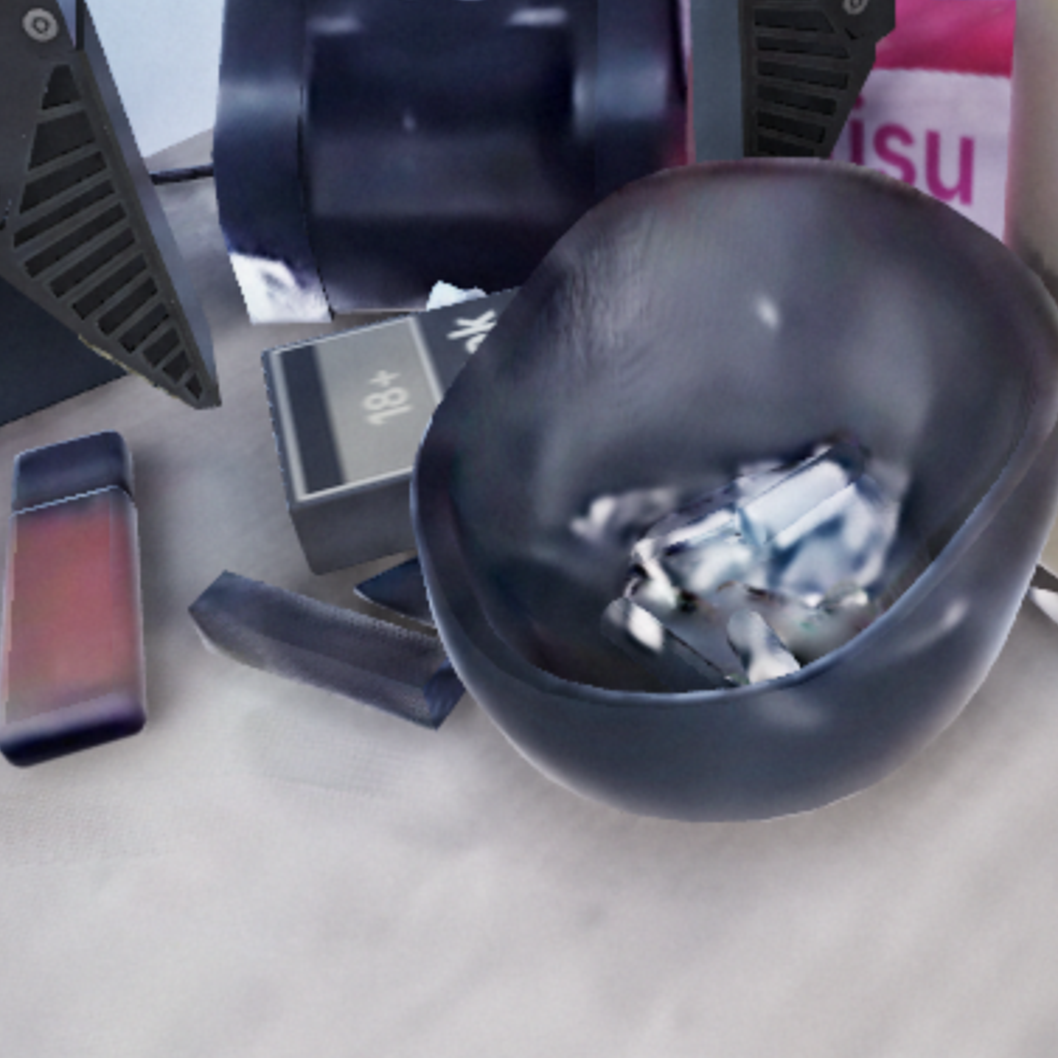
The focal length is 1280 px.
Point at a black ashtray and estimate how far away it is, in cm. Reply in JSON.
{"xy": [725, 265], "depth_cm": 21.2}
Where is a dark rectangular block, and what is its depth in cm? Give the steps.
Position in the image: (251, 610)
Opposite edges: (313, 687), (341, 609)
Apparent size = √((341 - 313)² + (687 - 609)²) = 83 px
Physical size ≈ 1.4 cm
Depth = focal length × physical size / apparent size = 1280 × 1.4 / 83 = 21.6 cm
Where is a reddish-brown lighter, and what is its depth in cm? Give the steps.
Position in the image: (49, 674)
Opposite edges: (2, 599), (140, 599)
Apparent size = 140 - 2 = 138 px
Physical size ≈ 2.4 cm
Depth = focal length × physical size / apparent size = 1280 × 2.4 / 138 = 22.3 cm
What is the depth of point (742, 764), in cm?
17.0
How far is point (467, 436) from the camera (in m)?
0.199
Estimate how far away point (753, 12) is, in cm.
21.4
